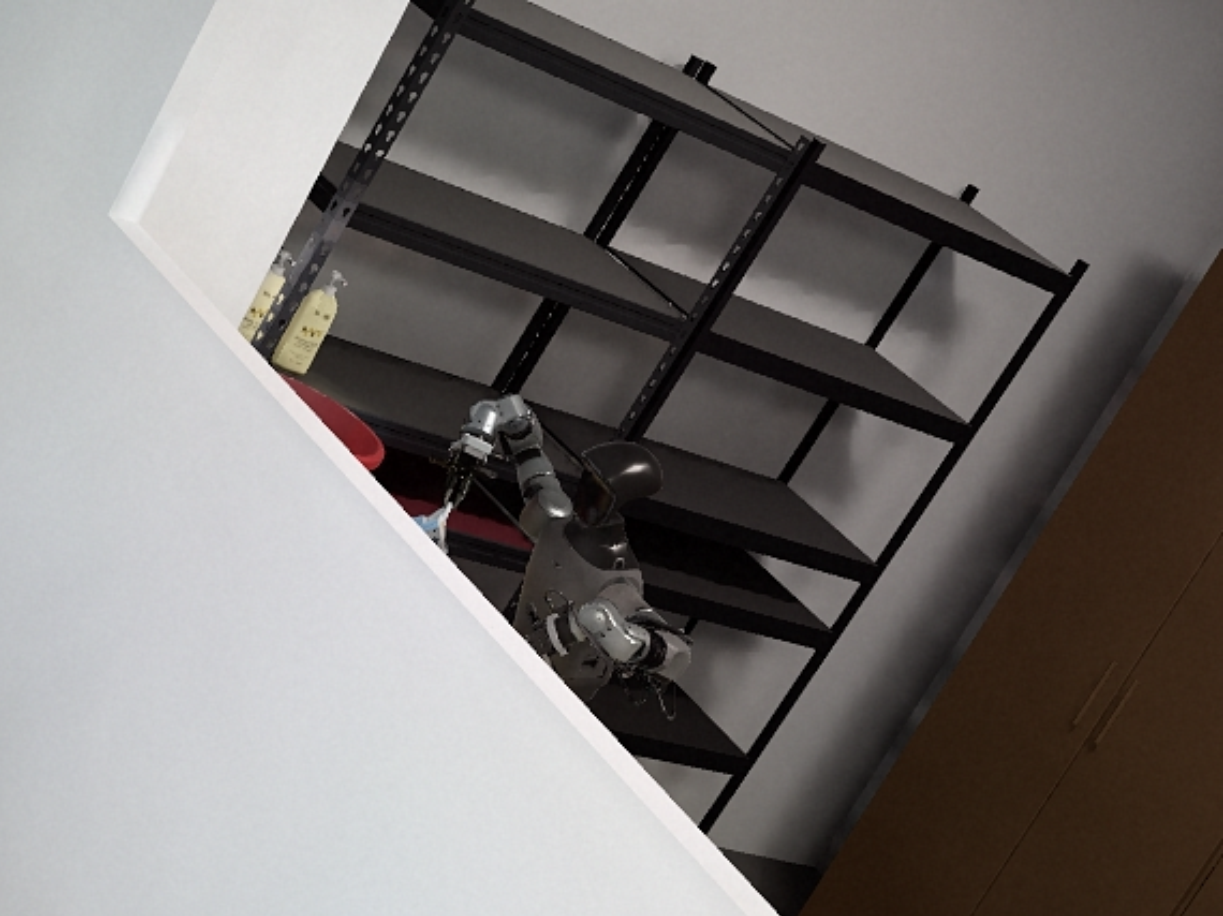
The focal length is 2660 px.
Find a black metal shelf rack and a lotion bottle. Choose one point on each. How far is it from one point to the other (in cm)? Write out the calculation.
Black metal shelf rack: pixel (443, 211), depth ≈ 494.3 cm
Lotion bottle: pixel (320, 318), depth ≈ 485.7 cm
Difference across the image ≈ 30.2 cm
Depth difference = 494.3 - 485.7 = 8.6 cm
Distance = √(difference across the image² + depth difference²) = √(30.2² + 8.6²) = 31.4 cm
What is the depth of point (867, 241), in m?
5.957
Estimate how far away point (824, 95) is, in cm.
568.1
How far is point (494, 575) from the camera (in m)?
5.931
